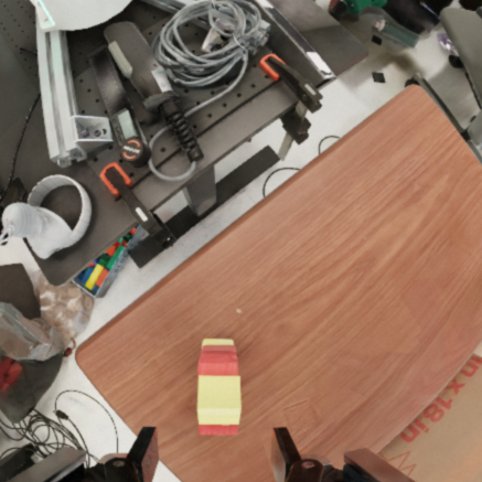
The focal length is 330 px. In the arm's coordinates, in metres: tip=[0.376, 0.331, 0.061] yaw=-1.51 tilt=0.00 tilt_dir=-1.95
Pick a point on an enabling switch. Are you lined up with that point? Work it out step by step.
Enabling switch: at (145, 75)
Spot straight below the gripper: (215, 401)
Error right in the image ≈ -0.093 m
Error up in the image ≈ 0.341 m
Image right, in the arm's axes = (cos(yaw), sin(yaw)) = (cos(-1.51), sin(-1.51)) = (0.061, -0.998)
Image up, in the arm's axes = (-sin(yaw), cos(yaw)) = (0.998, 0.061)
Move = error right × image right + error up × image up = -0.093 × (0.061, -0.998) + 0.341 × (0.998, 0.061) = (0.335, 0.114) m
Goal = tip + move = (0.376, 0.331) + (0.335, 0.114) = (0.711, 0.445) m
Length of the move = √(0.335² + 0.114²) = 0.354 m
Lined up (within 0.02 m)? 0.354 ≥ 0.02, so no
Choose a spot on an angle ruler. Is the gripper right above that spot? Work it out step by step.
Angle ruler: at (115, 98)
Spot straight below the gripper: (215, 401)
Error right in the image ≈ -0.139 m
Error up in the image ≈ 0.326 m
Image right, in the arm's axes = (cos(yaw), sin(yaw)) = (cos(-1.51), sin(-1.51)) = (0.061, -0.998)
Image up, in the arm's axes = (-sin(yaw), cos(yaw)) = (0.998, 0.061)
Move = error right × image right + error up × image up = -0.139 × (0.061, -0.998) + 0.326 × (0.998, 0.061) = (0.317, 0.159) m
Goal = tip + move = (0.376, 0.331) + (0.317, 0.159) = (0.693, 0.490) m
Length of the move = √(0.317² + 0.159²) = 0.355 m
Lined up (within 0.02 m)? 0.355 ≥ 0.02, so no
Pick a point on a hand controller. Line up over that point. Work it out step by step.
Hand controller: at (43, 227)
Spot straight below the gripper: (215, 401)
Error right in the image ≈ -0.201 m
Error up in the image ≈ 0.140 m
Image right, in the arm's axes = (cos(yaw), sin(yaw)) = (cos(-1.51), sin(-1.51)) = (0.061, -0.998)
Image up, in the arm's axes = (-sin(yaw), cos(yaw)) = (0.998, 0.061)
Move = error right × image right + error up × image up = -0.201 × (0.061, -0.998) + 0.140 × (0.998, 0.061) = (0.127, 0.209) m
Goal = tip + move = (0.376, 0.331) + (0.127, 0.209) = (0.503, 0.540) m
Length of the move = √(0.127² + 0.209²) = 0.245 m
Lined up before moving (within 0.02 m)? 0.245 ≥ 0.02, so no
